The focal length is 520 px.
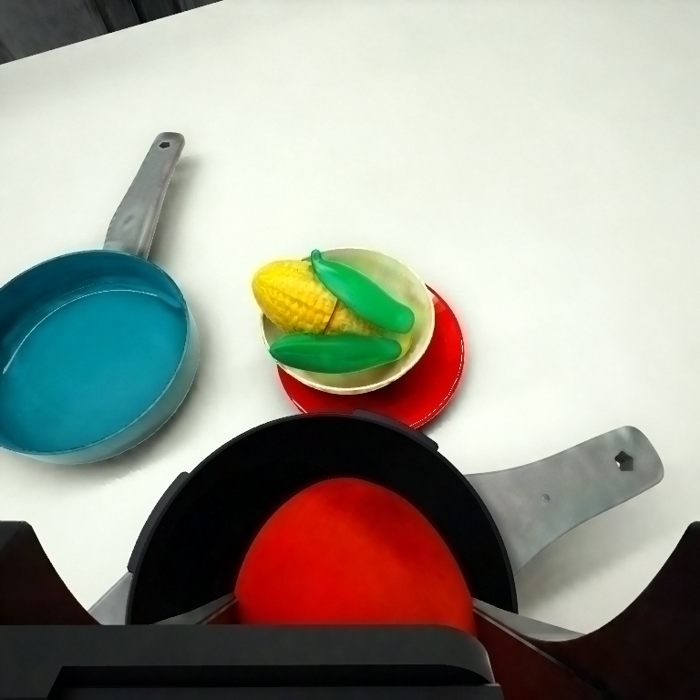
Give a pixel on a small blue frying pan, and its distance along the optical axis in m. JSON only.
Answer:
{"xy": [107, 355], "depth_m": 0.285}

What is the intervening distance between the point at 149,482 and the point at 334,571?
174mm

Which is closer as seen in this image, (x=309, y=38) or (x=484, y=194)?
(x=484, y=194)

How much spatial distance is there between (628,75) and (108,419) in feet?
1.356

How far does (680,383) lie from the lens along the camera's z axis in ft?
0.888

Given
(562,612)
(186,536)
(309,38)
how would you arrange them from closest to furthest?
(186,536)
(562,612)
(309,38)

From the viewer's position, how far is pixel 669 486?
0.248m

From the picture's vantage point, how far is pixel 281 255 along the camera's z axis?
12.36 inches

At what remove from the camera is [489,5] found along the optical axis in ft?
1.363

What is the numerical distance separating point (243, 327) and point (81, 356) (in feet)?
0.291

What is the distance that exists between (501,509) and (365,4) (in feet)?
1.364

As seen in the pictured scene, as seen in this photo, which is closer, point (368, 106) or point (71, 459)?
point (71, 459)

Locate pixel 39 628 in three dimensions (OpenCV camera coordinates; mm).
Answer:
(-22, 19, 37)

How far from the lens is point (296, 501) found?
5.38 inches

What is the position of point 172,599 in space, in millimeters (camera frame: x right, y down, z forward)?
(-64, 90, 189)

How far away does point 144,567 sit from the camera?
0.153 m

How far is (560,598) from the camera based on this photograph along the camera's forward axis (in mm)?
228

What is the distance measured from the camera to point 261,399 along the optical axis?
273mm
